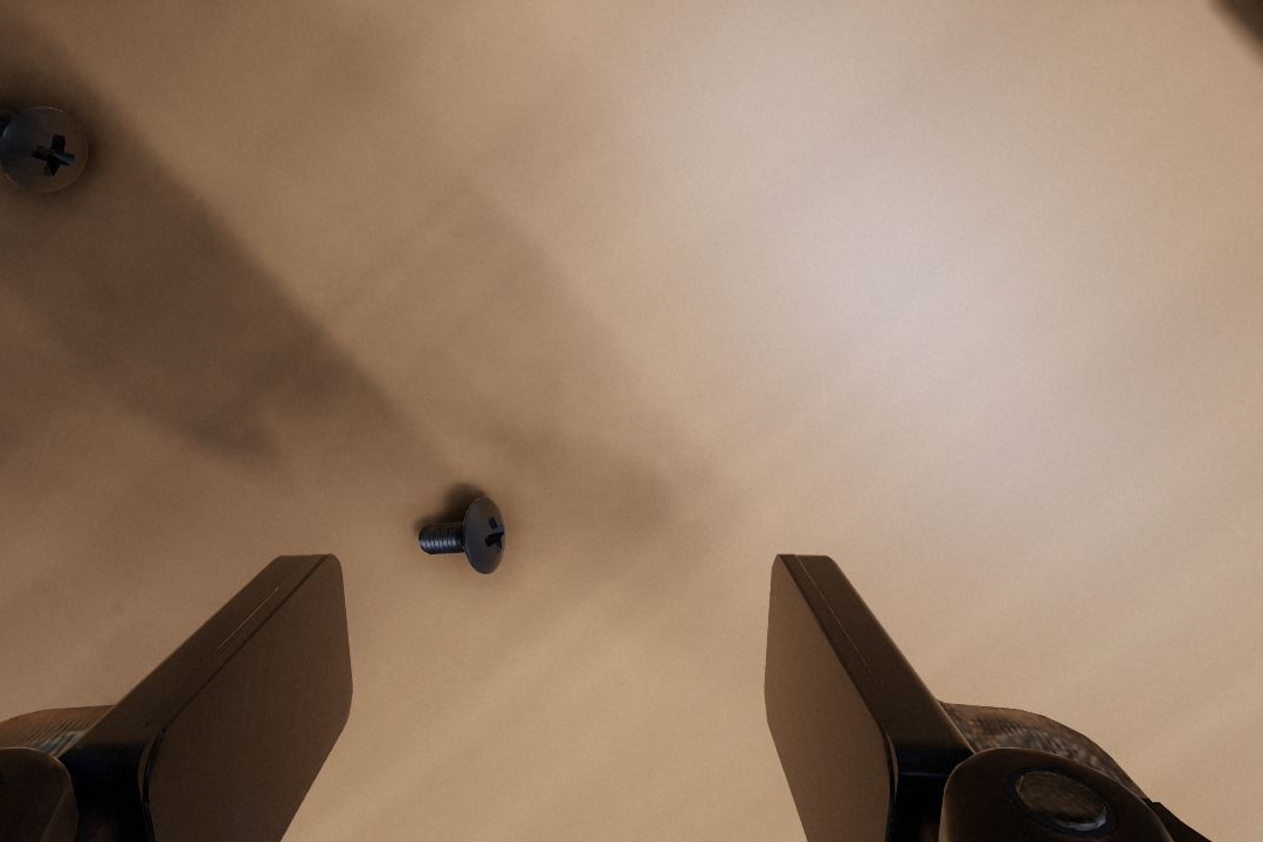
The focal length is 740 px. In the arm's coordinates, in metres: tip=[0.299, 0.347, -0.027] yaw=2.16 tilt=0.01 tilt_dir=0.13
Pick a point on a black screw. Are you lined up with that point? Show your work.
Black screw: at (32, 154)
Where the gripper would land: (580, 473)
Offset right in the image ≈ -0.093 m
Offset up in the image ≈ 0.061 m
Image right, in the arm's axes = (cos(yaw), sin(yaw)) = (cos(2.16), sin(2.16)) = (-0.556, 0.831)
Image up, in the arm's axes = (-sin(yaw), cos(yaw)) = (-0.831, -0.556)
Move = offset right * image right + offset up * image up = -0.093 * (-0.556, 0.831) + 0.061 * (-0.831, -0.556) = (0.001, -0.111) m
Target = tip + move = (0.299, 0.347) + (0.001, -0.111) = (0.300, 0.236) m
Distance to move = sqrt(0.001^2 + (-0.111)^2) = 0.111 m
Lined up (within 0.02 m)? 0.111 >= 0.02, so no
